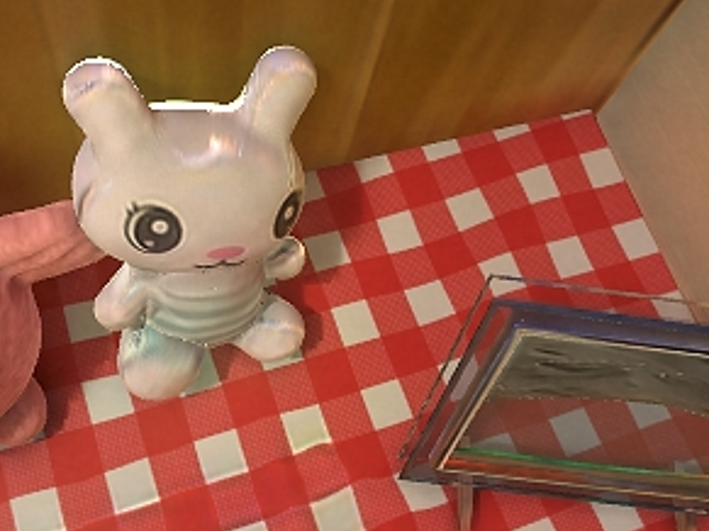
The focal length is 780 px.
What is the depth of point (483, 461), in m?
0.43
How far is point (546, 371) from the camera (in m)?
0.36
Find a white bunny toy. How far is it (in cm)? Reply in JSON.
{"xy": [198, 293], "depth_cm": 39.5}
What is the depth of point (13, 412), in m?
0.41
